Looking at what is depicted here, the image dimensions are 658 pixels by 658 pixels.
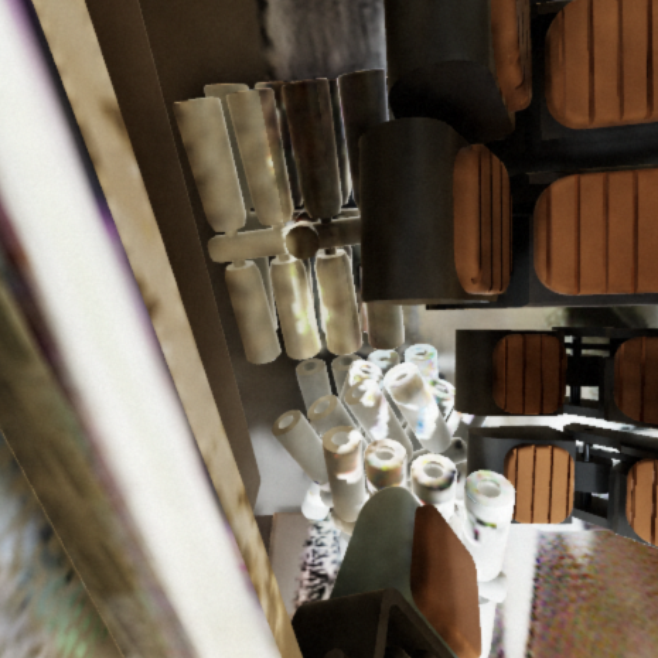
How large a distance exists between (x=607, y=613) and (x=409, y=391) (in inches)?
3.75

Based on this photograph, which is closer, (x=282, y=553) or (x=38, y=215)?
(x=38, y=215)

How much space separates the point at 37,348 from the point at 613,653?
155 millimetres

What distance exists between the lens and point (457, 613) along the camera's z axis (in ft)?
0.208

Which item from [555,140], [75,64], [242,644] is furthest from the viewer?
[555,140]

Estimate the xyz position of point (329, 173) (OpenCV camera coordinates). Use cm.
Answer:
(0.0, -3.2, 8.4)

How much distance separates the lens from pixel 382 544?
7.0cm

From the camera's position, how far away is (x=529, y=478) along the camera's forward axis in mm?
89

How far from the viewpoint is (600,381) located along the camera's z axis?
9.0cm

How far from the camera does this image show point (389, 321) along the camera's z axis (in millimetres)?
99

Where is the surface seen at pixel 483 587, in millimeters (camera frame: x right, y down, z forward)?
(35, 58, 89)

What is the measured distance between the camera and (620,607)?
4.61 inches

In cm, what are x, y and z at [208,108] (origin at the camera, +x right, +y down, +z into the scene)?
(-2.4, -4.3, 8.0)

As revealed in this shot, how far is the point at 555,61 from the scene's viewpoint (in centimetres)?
5.7

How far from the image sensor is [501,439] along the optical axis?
9.1cm

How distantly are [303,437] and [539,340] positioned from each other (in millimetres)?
62

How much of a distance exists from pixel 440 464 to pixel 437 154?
0.212ft

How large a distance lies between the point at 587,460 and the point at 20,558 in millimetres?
110

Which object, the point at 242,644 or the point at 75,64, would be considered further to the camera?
the point at 242,644

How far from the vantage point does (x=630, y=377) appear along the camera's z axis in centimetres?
8.2

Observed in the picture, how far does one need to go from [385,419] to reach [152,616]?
7.3 cm

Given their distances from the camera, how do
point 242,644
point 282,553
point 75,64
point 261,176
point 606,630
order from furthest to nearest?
point 282,553, point 606,630, point 261,176, point 242,644, point 75,64
